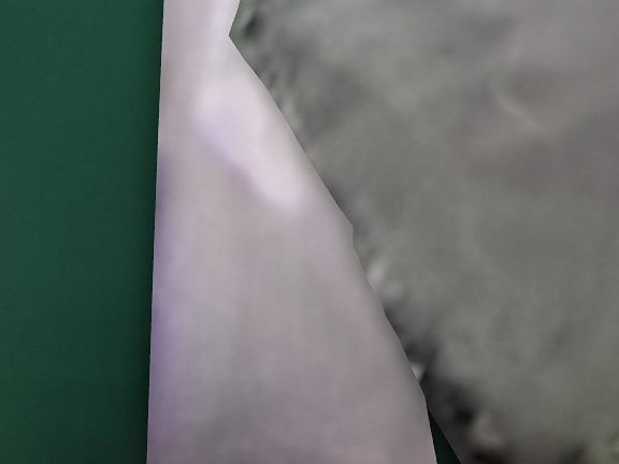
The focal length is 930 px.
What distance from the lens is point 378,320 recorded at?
0.11 m

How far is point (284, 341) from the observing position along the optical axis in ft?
0.35

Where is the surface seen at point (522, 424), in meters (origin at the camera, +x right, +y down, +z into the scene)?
(0.024, 0.022, 0.105)

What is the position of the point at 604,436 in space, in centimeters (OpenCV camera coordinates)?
(3.3, 2.3, 10.4)

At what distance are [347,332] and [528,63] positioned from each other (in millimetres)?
37

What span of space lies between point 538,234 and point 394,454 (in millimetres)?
31

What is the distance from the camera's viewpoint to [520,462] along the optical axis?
0.353 feet

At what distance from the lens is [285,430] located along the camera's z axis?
0.11 meters

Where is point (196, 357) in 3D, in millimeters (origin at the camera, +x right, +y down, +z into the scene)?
(-13, 15, 108)

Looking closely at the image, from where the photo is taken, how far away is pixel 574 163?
0.10 meters

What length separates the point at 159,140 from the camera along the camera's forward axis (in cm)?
11.6

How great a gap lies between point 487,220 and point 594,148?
0.01 metres

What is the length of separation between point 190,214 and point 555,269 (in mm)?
43

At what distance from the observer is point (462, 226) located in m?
0.10

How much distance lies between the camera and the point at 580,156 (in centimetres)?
9.5

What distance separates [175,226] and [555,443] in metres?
0.05

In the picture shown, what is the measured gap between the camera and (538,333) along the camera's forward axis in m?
0.10

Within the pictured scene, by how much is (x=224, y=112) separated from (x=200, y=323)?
26 mm
